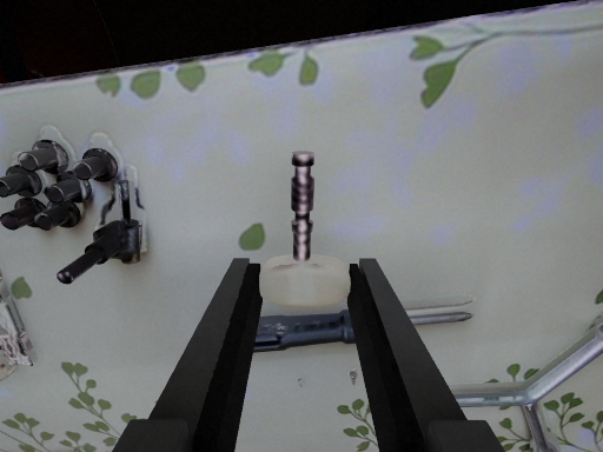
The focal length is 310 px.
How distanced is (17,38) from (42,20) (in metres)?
0.069

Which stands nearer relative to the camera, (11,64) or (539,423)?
(539,423)

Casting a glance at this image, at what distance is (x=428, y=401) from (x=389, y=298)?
0.024m

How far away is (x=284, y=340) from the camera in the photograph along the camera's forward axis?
0.150m

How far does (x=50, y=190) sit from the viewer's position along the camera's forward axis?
12.6cm

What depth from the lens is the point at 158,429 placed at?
0.115 ft

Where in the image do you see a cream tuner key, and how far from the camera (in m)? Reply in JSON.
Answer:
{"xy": [324, 281], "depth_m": 0.076}

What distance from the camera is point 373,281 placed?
0.229 ft

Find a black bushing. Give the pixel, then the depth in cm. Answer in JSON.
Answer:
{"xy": [38, 158], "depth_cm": 12.1}

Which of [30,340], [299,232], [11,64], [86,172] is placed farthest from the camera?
[11,64]

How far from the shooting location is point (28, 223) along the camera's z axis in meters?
0.135

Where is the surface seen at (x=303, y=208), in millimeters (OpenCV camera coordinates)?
(0, -4, 70)

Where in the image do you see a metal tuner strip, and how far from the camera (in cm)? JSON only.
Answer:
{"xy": [6, 319], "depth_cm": 16.1}

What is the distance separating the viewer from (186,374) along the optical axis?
0.047 m

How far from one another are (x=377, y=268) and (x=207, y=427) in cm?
4.9

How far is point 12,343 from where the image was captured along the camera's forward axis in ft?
0.547

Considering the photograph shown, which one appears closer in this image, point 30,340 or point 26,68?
point 30,340

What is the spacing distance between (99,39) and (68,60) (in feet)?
0.347

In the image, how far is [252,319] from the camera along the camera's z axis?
0.066 metres

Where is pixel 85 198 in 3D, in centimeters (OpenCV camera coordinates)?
(-9.6, -1.2, 13.6)
